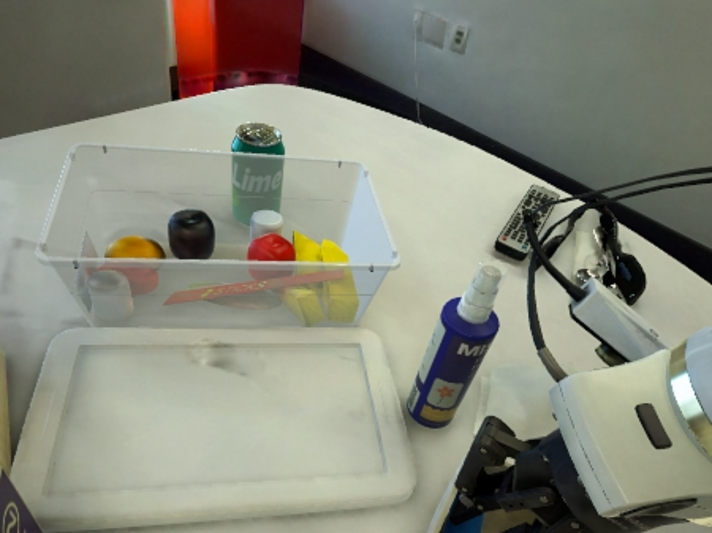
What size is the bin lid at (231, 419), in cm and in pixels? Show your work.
Actual size: about 33.5 cm
Endpoints: (20, 433), (400, 408)
Size in the image = sqrt((400 - 20)^2 + (433 - 408)^2) = 381 px
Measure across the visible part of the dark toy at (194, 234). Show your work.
Actual size: about 5.2 cm
Endpoints: (167, 234), (214, 234)
Size in the image = 214 - 167 = 47 px
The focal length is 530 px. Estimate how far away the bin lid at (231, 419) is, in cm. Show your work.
Distance = focal length * actual size / size in the image = 530 * 33.5 / 381 = 46.6 cm
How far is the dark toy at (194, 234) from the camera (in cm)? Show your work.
Distance = focal length * actual size / size in the image = 530 * 5.2 / 47 = 58.6 cm
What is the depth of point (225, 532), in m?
0.428
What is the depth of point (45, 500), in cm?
40.8
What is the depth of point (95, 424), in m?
0.464
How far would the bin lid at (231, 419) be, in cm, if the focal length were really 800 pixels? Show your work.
Distance = focal length * actual size / size in the image = 800 * 33.5 / 381 = 70.3 cm
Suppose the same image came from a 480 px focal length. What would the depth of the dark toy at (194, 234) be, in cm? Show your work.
Distance = focal length * actual size / size in the image = 480 * 5.2 / 47 = 53.1 cm
